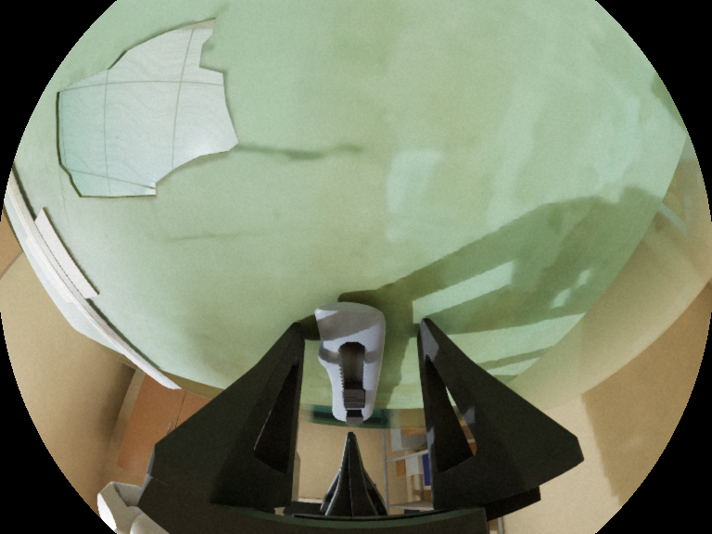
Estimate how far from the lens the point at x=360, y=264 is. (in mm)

80 millimetres.

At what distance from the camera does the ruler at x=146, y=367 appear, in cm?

14.7 centimetres.

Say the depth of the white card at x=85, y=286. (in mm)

87 millimetres.

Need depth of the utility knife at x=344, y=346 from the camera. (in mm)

101 millimetres.

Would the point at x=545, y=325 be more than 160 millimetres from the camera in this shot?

Nope.

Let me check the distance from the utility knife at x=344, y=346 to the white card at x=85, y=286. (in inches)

6.5 inches.

